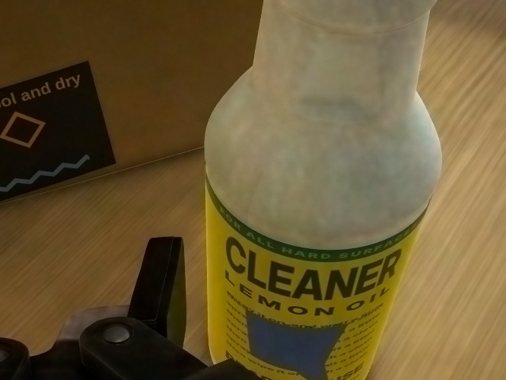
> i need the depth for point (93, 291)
approximately 30.9 centimeters
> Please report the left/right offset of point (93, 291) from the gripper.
left 9.1 centimeters
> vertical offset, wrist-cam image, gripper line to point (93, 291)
down 7.6 centimeters
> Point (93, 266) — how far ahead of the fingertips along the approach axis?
approximately 12.8 centimeters
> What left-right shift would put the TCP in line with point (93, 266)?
left 9.3 centimeters
